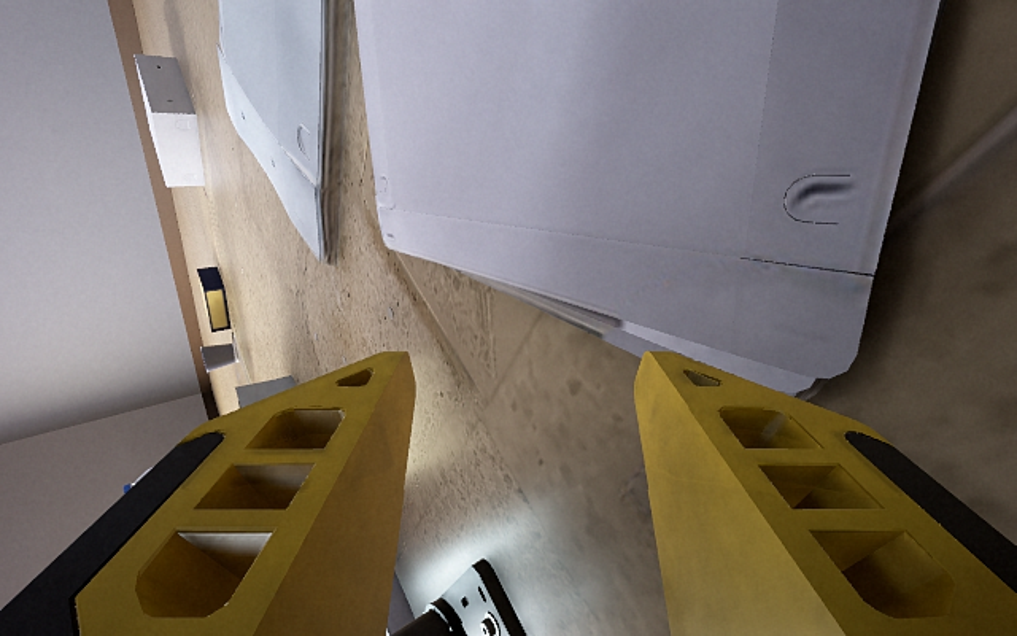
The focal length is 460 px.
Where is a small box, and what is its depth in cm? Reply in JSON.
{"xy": [210, 282], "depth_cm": 127.3}
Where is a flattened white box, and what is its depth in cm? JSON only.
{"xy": [262, 31], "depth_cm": 37.4}
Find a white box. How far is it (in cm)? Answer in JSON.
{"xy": [158, 75], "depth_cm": 101.2}
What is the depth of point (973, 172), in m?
0.090
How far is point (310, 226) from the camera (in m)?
0.408
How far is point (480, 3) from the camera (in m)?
0.166
